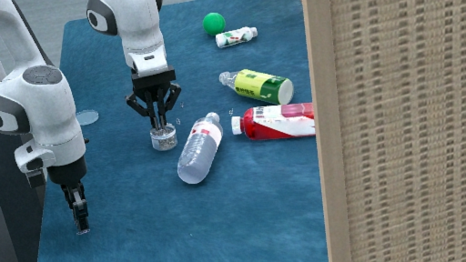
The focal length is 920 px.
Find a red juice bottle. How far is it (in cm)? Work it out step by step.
Position in the image: (258, 123)
Edge pixels: (275, 105), (278, 138)
Apparent size = √((278 − 275)² + (138 − 105)²) = 33 px
Real size ≈ 7.4 cm
Depth = focal length × real size / apparent size = 920 × 7.4 / 33 = 206.3 cm
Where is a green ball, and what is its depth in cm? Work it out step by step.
Position in the image: (211, 26)
Edge pixels: (203, 24), (225, 24)
Apparent size = 225 − 203 = 22 px
Real size ≈ 6.2 cm
Depth = focal length × real size / apparent size = 920 × 6.2 / 22 = 259.3 cm
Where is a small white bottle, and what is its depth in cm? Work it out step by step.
Position in the image: (241, 35)
Edge pixels: (216, 41), (251, 32)
Apparent size = √((251 − 216)² + (41 − 32)²) = 36 px
Real size ≈ 10.0 cm
Depth = focal length × real size / apparent size = 920 × 10.0 / 36 = 255.6 cm
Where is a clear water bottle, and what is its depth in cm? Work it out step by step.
Position in the image: (196, 154)
Edge pixels: (185, 144), (214, 156)
Apparent size = √((214 − 185)² + (156 − 144)²) = 31 px
Real size ≈ 6.7 cm
Depth = focal length × real size / apparent size = 920 × 6.7 / 31 = 198.8 cm
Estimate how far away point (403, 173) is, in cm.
123.9
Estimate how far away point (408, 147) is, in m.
1.221
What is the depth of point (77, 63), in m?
2.526
